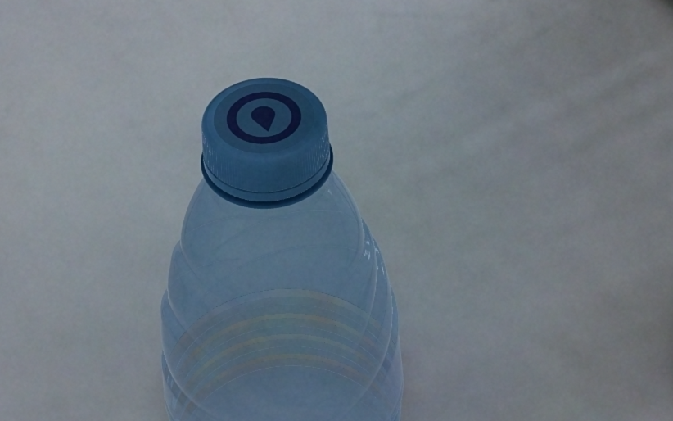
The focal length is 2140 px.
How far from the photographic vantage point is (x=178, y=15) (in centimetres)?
79.4

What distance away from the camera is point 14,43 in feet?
2.578

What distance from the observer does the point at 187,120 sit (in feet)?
2.477

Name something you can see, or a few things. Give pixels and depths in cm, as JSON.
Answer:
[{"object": "clear blue water bottle", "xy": [283, 282], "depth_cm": 53.2}]

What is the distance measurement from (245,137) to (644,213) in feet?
0.782

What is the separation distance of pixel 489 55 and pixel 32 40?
0.167 metres

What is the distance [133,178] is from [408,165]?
0.095 m

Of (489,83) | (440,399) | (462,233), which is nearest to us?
(440,399)

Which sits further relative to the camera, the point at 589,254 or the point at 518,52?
the point at 518,52

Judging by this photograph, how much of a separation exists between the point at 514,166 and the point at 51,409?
181 millimetres

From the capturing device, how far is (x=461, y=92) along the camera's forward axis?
0.761 m

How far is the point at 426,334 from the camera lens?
26.93 inches

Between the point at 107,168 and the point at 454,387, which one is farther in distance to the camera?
the point at 107,168

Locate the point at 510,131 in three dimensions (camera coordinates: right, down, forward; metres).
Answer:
(0.061, -0.028, 0.747)

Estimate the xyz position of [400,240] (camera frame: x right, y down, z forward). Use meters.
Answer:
(0.021, 0.010, 0.713)

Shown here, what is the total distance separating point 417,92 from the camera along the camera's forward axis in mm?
761

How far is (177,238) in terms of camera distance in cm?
71.6

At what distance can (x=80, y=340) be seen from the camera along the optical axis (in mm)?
687
